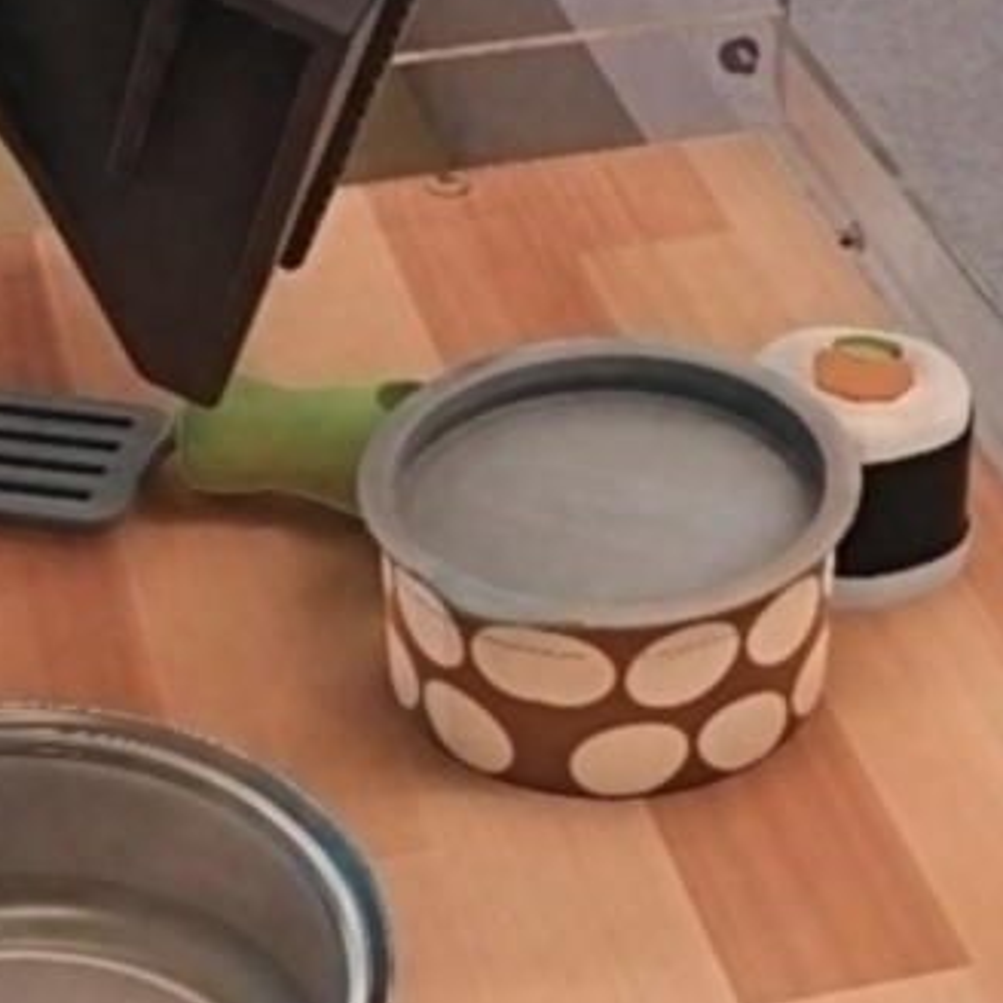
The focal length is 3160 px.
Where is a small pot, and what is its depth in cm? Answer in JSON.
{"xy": [683, 496], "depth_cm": 43.3}
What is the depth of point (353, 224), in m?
0.552
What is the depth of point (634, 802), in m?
0.419
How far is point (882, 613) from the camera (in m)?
0.454
